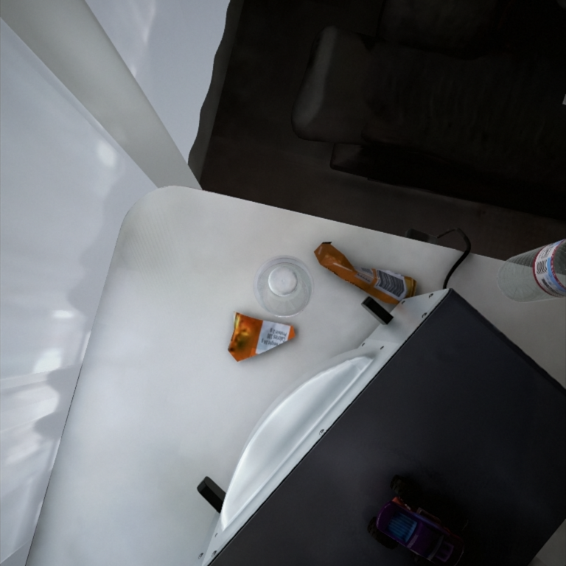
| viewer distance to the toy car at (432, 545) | 13.1 inches |
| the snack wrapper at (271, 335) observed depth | 23.4 inches |
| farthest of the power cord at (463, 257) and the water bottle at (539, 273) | the power cord |
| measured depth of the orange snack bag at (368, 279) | 23.2 inches |
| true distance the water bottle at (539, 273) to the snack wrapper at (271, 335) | 12.9 inches |
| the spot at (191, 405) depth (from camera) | 23.4 inches |
